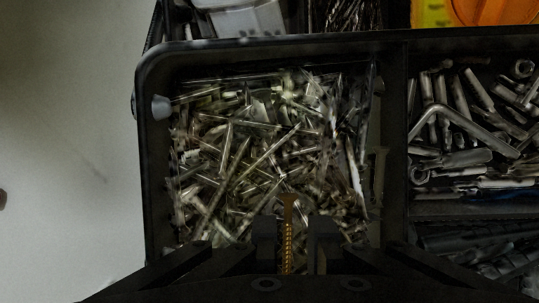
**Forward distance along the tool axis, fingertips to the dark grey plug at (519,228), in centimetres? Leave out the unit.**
0.8

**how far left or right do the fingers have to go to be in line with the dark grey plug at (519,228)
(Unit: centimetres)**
right by 7.8

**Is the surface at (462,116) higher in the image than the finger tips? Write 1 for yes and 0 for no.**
1

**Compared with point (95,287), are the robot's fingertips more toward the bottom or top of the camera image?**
top

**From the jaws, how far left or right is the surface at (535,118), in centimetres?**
right by 8.9

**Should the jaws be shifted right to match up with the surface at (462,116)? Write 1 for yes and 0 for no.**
1

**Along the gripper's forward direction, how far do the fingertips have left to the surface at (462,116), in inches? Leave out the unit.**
0.5

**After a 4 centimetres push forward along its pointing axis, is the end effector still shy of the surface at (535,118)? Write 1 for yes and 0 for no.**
0

